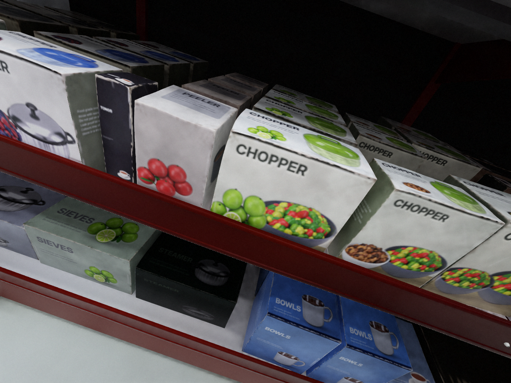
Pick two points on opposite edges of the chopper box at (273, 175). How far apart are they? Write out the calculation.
Physical span ≈ 12.4 cm
Opposite edges: (222, 157), (357, 206)
Span in pixels = √((357 - 222)² + (206 - 157)²) = 144 px
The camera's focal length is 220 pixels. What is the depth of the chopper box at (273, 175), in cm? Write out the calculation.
Depth = focal length × physical span / span in pixels = 220 × 12.4 / 144 = 18.9 cm
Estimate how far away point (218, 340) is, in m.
0.435
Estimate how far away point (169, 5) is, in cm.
63.4
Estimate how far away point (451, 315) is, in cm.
22.4
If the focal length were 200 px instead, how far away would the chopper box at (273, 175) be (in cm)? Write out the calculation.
Depth = focal length × physical span / span in pixels = 200 × 12.4 / 144 = 17.2 cm
